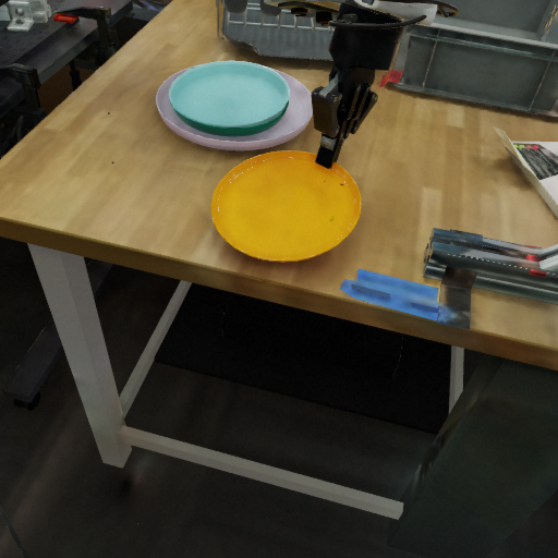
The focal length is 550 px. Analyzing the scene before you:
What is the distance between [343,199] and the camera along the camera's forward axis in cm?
66.2

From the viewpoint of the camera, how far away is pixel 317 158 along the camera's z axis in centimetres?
69.0

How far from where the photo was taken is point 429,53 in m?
0.916

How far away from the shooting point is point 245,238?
2.084ft

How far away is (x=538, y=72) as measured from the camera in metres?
0.893

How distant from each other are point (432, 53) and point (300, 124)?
26.1 cm

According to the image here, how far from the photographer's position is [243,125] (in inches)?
31.40

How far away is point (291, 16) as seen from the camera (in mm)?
1081

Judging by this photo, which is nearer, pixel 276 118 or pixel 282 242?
pixel 282 242

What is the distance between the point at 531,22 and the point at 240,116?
0.739 meters

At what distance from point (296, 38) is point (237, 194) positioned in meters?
0.498

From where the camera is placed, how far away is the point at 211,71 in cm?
91.4

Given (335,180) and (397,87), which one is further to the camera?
(397,87)

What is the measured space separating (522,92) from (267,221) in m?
0.558

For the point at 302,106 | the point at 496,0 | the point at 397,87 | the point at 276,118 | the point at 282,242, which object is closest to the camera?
the point at 282,242

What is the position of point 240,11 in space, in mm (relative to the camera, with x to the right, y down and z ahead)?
(-66, -454, 939)

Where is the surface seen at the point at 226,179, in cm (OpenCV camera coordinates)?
(-6.5, -12.4, 68.6)
